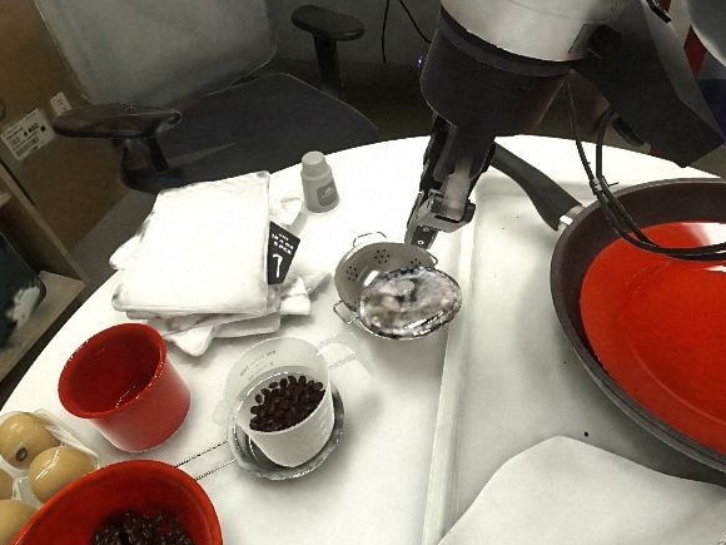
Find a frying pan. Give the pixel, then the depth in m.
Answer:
[581,242], 0.521 m

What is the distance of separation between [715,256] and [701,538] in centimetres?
16.8

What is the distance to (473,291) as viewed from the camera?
532 millimetres

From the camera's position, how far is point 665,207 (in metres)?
0.542

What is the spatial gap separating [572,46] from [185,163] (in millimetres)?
996

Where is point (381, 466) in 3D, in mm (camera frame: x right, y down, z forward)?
(14, 159, 426)

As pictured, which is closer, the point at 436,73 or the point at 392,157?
the point at 436,73

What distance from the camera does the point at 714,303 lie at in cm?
48.4

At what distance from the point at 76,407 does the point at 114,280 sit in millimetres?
234

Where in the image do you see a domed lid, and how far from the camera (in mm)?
(387, 306), 455 mm

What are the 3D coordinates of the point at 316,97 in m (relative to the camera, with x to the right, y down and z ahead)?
(-0.119, -0.437, 1.244)

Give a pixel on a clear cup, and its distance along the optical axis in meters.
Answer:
[339, 347], 0.416 meters

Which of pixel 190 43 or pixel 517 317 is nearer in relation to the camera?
pixel 517 317

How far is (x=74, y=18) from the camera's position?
3.455ft

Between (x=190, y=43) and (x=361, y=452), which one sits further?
(x=190, y=43)

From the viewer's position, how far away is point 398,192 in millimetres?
655

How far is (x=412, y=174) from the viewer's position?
0.676 meters

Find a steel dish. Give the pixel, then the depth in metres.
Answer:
(260, 467), 0.409 metres

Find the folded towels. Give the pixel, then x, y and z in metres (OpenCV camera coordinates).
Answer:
[204, 246], at (-0.166, -0.028, 0.522)

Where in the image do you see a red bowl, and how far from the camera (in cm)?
(123, 486), 39.4 cm

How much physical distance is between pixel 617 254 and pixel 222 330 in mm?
401

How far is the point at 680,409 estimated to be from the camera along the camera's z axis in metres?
0.410

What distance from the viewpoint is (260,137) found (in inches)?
46.18
